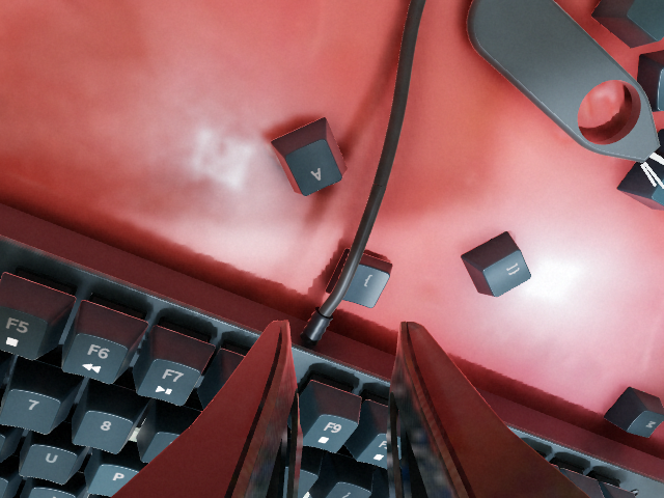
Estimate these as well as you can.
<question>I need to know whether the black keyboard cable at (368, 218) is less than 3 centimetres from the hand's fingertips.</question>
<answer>no</answer>
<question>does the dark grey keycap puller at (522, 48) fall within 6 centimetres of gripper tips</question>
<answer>no</answer>
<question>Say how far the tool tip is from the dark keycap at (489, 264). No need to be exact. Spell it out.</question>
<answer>nine centimetres</answer>
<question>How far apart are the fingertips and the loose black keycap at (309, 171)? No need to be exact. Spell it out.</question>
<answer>seven centimetres</answer>
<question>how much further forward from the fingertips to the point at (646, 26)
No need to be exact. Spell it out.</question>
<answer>nine centimetres</answer>
